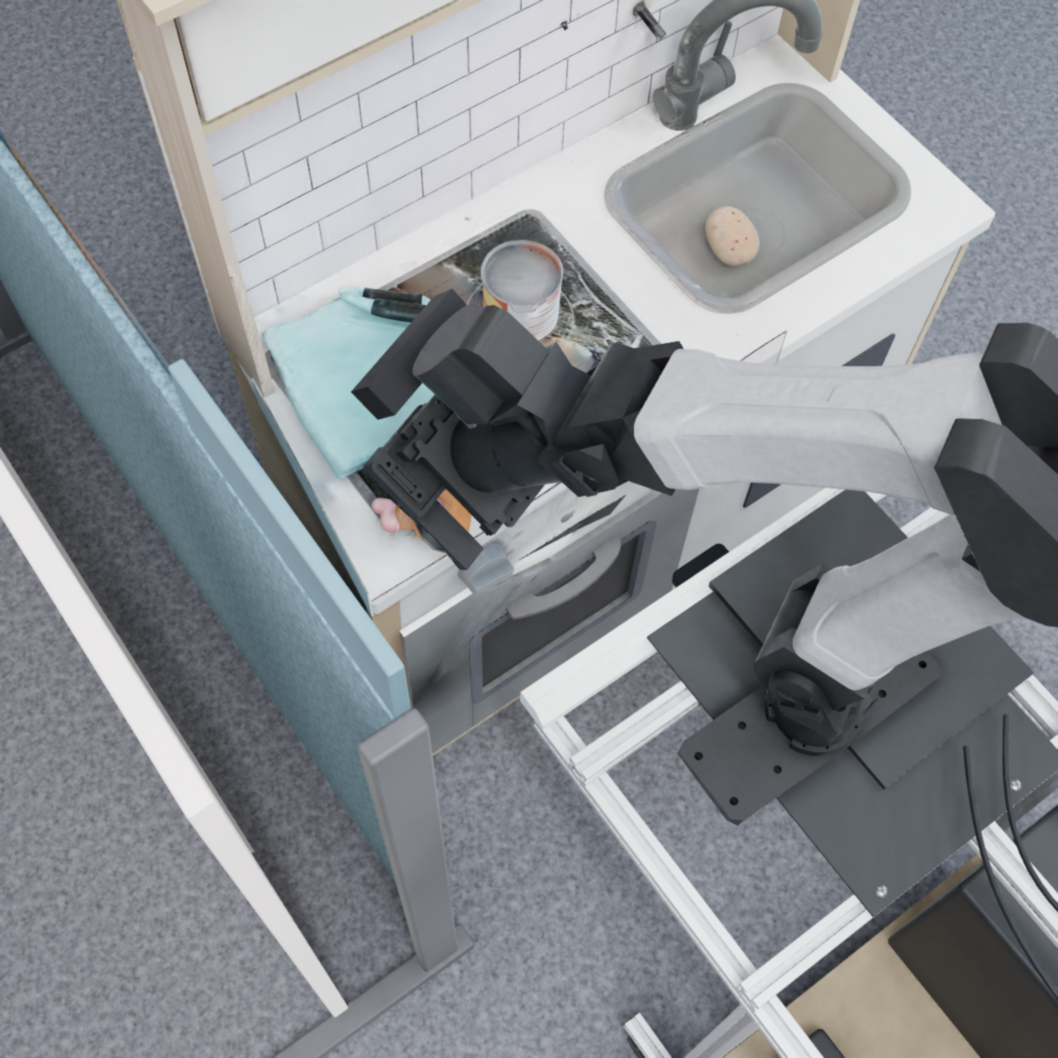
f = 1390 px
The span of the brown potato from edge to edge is 4 cm.
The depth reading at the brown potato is 124 cm.
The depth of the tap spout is 117 cm.
